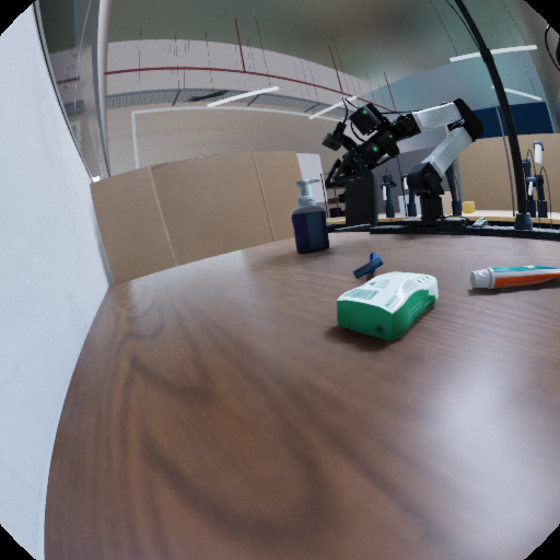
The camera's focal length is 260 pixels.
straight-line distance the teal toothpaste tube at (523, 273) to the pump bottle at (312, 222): 0.44 meters
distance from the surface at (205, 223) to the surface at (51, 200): 0.61 meters
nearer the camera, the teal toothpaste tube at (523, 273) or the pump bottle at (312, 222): the teal toothpaste tube
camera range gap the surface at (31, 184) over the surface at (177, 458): 0.06 meters
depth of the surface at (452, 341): 0.14 meters
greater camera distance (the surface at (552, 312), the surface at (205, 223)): the surface at (205, 223)
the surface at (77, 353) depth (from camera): 0.21 meters
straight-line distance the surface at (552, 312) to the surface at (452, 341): 0.11 meters
